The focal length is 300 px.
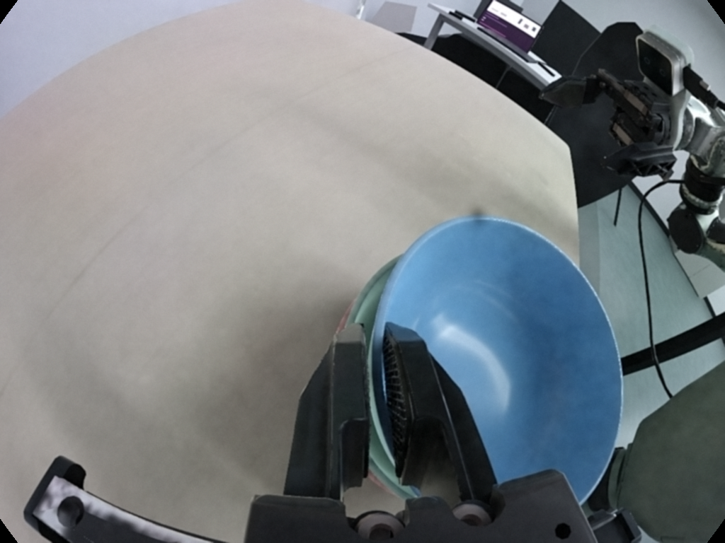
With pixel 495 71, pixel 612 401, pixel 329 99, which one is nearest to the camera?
pixel 612 401

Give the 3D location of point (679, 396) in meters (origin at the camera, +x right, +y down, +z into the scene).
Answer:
(0.360, 0.142, 0.184)

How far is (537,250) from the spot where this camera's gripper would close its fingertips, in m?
0.094

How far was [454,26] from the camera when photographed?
3.751 ft

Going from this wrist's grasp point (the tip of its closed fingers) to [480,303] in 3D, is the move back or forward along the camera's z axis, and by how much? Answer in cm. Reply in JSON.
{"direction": "forward", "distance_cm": 5.3}

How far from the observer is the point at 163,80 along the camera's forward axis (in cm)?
26.4

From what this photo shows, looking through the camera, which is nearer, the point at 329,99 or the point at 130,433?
the point at 130,433

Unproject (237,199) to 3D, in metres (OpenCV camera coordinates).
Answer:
(-0.098, -0.057, 0.219)

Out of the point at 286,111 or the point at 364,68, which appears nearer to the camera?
the point at 286,111

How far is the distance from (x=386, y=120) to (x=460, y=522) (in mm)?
366

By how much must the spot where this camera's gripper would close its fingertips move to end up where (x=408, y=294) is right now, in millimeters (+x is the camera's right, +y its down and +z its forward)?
(15, -7, 29)

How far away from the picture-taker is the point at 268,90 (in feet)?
0.974

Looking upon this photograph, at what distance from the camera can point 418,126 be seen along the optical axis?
0.339 meters

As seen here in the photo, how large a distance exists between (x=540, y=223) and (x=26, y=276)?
1.729 feet

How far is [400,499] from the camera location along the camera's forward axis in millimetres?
154

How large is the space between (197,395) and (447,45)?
1952 millimetres

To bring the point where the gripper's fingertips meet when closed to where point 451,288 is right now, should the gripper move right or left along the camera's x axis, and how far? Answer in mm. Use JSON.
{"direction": "right", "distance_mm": 40}

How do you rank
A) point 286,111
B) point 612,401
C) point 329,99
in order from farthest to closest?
point 329,99 > point 286,111 > point 612,401

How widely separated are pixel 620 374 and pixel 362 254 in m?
0.189

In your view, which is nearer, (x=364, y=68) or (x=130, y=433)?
(x=130, y=433)

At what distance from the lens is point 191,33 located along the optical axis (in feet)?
1.102

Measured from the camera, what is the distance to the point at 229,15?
15.63 inches

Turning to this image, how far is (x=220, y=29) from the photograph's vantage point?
0.359 meters

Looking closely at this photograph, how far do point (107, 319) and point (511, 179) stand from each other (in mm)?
442

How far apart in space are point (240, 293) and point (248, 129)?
0.170m

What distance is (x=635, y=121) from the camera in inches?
6.19

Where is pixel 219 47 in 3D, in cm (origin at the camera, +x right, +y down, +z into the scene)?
(-21.2, -33.4, 32.7)
